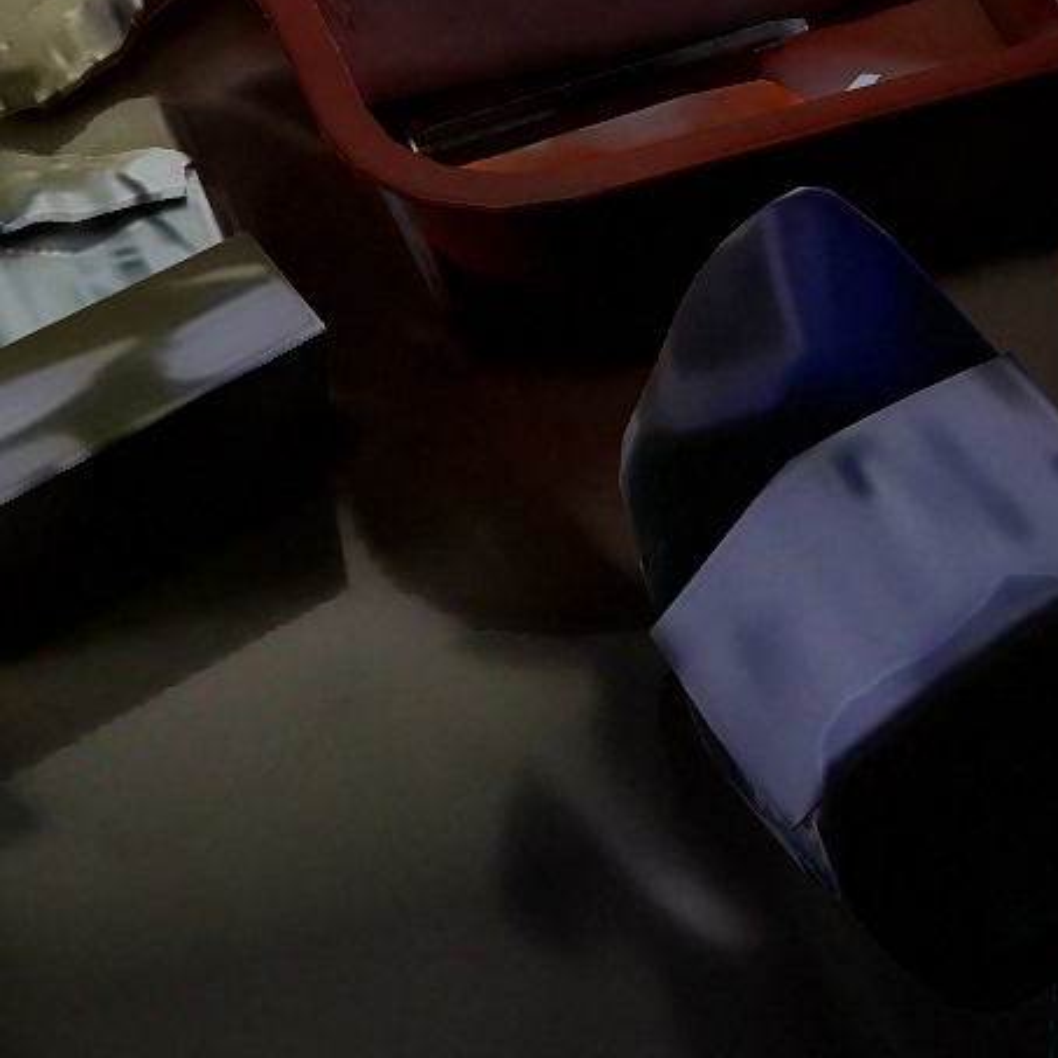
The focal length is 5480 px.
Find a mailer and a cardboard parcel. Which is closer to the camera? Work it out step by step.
Mailer: at (874, 659), depth ≈ 145.0 cm
Cardboard parcel: at (195, 342), depth ≈ 160.7 cm
Comparison: 145.0 < 160.7
Closer: mailer
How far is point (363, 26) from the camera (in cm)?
174.9
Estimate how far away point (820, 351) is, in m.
1.528
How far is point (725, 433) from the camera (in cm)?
154.6
